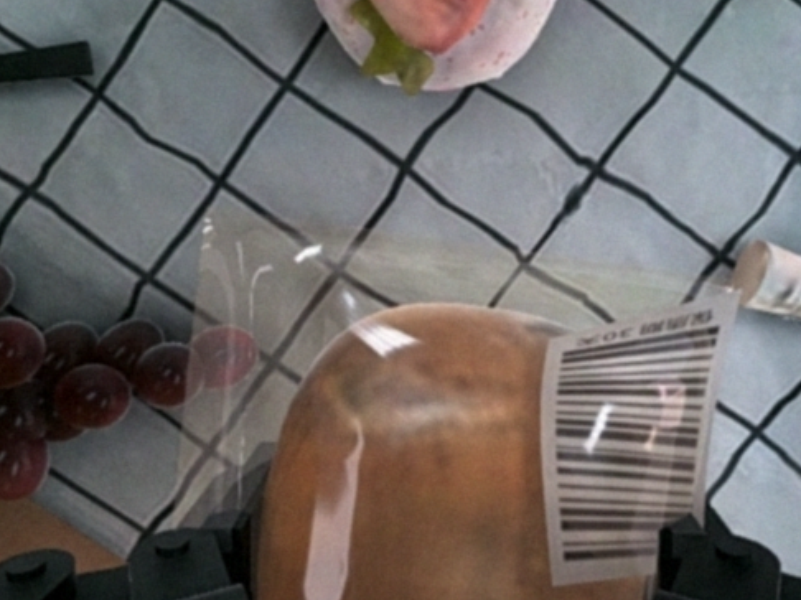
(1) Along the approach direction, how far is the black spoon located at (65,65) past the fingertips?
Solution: 8.2 cm.
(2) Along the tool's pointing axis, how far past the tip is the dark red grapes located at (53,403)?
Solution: 5.9 cm.
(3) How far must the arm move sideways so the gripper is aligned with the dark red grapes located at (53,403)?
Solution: 11.8 cm to the left.
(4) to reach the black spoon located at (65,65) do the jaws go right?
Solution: No.
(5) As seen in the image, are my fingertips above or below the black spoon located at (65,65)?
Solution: Below.
